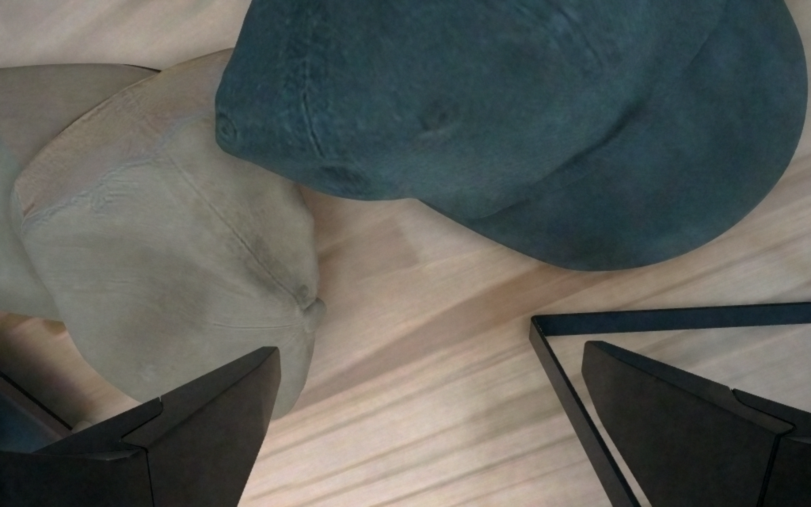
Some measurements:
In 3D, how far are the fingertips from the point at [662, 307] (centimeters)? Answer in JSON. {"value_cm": 19.9}
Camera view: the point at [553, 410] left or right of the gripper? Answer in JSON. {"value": "right"}
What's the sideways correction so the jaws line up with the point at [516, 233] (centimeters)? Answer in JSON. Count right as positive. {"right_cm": 5.0}
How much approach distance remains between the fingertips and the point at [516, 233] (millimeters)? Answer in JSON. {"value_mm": 90}
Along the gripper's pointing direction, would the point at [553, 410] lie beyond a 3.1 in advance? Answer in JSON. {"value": true}
